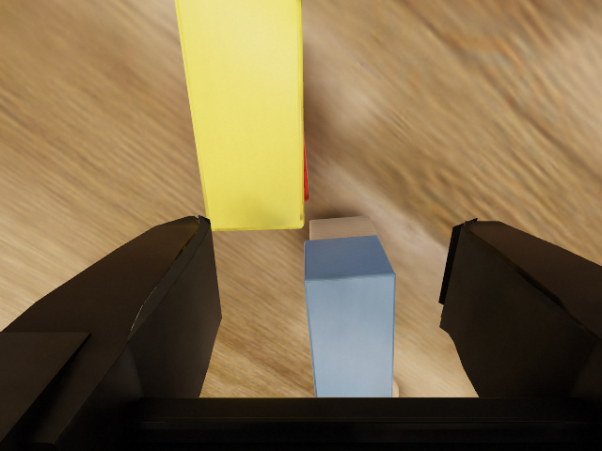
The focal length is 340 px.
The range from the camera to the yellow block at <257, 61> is 83 millimeters.
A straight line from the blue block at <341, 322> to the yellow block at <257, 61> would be 85 millimeters long.
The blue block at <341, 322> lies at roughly 117 millimeters from the camera.
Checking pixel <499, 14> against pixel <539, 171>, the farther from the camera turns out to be pixel <539, 171>.
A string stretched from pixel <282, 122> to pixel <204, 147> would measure 22 millimeters.
